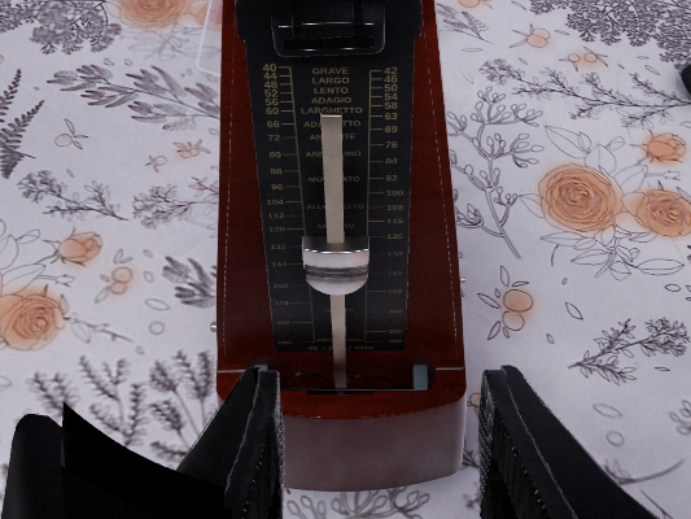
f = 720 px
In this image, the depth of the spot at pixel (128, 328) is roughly 0.311 meters.
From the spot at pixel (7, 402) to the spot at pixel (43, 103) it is 0.161 meters.
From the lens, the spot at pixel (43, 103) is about 0.375 meters away.
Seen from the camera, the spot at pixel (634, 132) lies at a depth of 0.361 meters.
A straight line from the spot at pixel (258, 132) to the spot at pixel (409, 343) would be 0.097 meters long.
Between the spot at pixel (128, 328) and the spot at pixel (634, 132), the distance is 0.262 meters.
